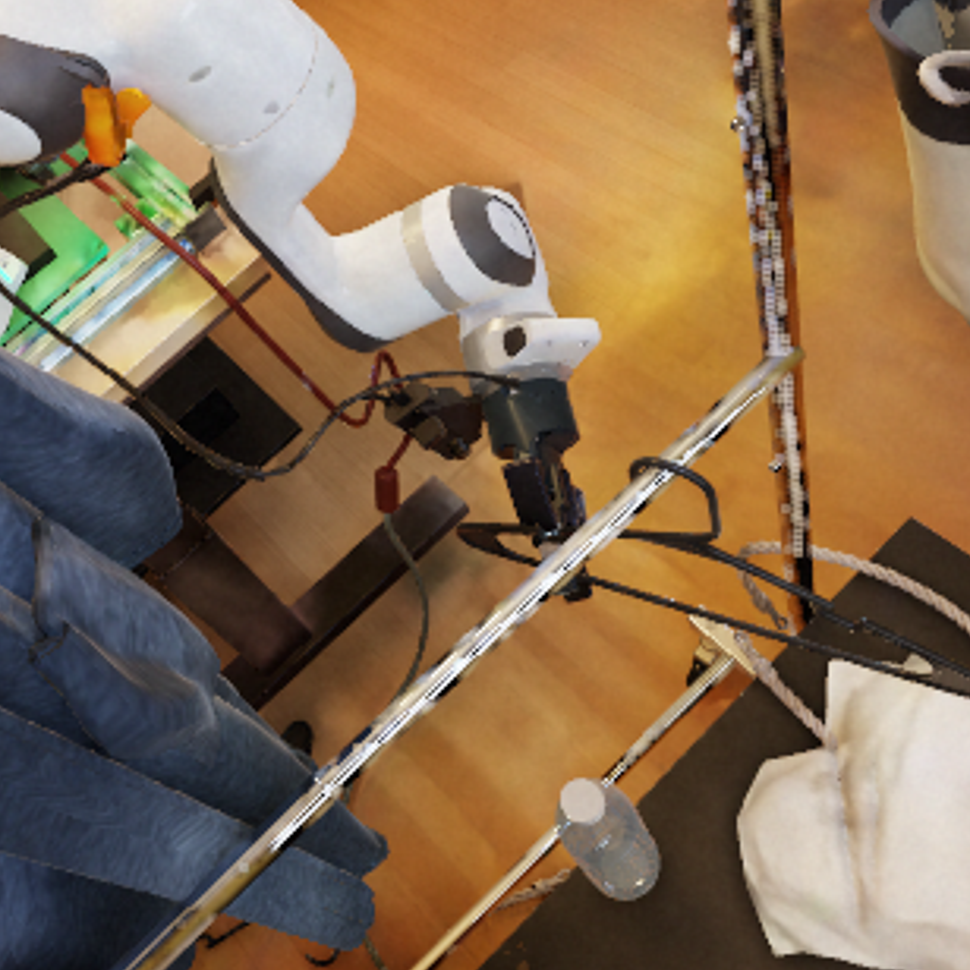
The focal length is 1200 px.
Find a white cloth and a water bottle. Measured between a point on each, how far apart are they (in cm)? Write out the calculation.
White cloth: at (936, 829), depth ≈ 89.4 cm
Water bottle: at (584, 810), depth ≈ 83.9 cm
Gap across the image ≈ 27.7 cm
Depth gap = 89.4 − 83.9 = 5.5 cm
Distance = √(gap across the image² + depth gap²) = √(27.7² + 5.5²) = 28.2 cm
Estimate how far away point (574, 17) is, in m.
2.267
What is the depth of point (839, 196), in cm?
184.1
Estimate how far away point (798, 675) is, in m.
1.035
